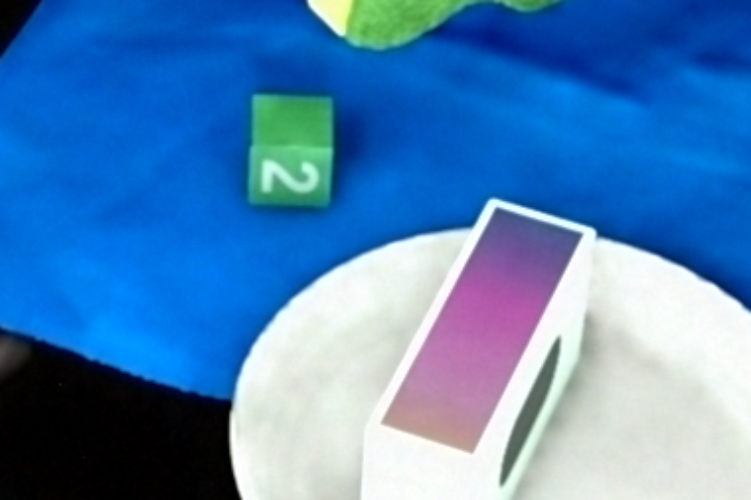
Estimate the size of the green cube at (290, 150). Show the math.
Actual span ≈ 4.0 cm
Edge pixels: (288, 205), (292, 96)
Span in the image = √((292 - 288)² + (205 - 96)²) = 109 px
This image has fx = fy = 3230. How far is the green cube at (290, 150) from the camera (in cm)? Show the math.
Distance = focal length · actual span / span in the image = 3230 · 4.0 / 109 = 118.5 cm
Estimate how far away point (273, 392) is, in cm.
111.4
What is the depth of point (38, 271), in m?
1.175
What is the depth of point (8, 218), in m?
1.196
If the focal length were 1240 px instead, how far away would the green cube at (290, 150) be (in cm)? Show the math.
Distance = focal length · actual span / span in the image = 1240 · 4.0 / 109 = 45.5 cm
